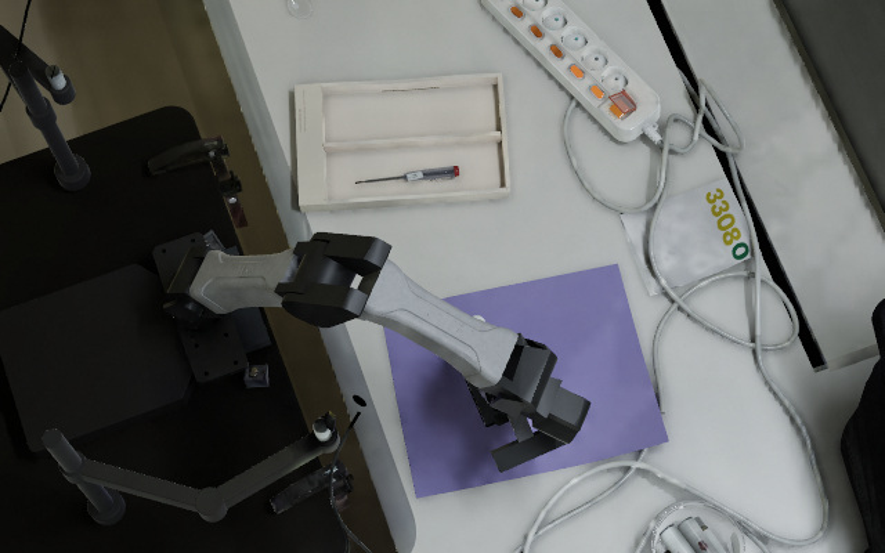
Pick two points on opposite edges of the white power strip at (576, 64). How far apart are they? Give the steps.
Physical span ≈ 7.9 cm
Endpoints: (560, 81), (601, 40)
Apparent span = √((601 − 560)² + (81 − 40)²) = 58 px
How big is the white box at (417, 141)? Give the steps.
Physical span ≈ 28.4 cm
Endpoints: (297, 148), (507, 136)
Apparent span = √((507 − 297)² + (148 − 136)²) = 210 px
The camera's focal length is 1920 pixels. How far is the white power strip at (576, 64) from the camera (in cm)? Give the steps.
Distance = focal length × physical span / apparent span = 1920 × 7.9 / 58 = 261.5 cm
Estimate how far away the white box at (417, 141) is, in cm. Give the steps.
Distance = focal length × physical span / apparent span = 1920 × 28.4 / 210 = 259.7 cm
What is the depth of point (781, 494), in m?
2.417
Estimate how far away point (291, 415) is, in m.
2.458
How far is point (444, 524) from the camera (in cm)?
242.0
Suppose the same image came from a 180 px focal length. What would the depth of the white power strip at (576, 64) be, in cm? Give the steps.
Distance = focal length × physical span / apparent span = 180 × 7.9 / 58 = 24.5 cm
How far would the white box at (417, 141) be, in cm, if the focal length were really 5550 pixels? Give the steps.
Distance = focal length × physical span / apparent span = 5550 × 28.4 / 210 = 750.6 cm
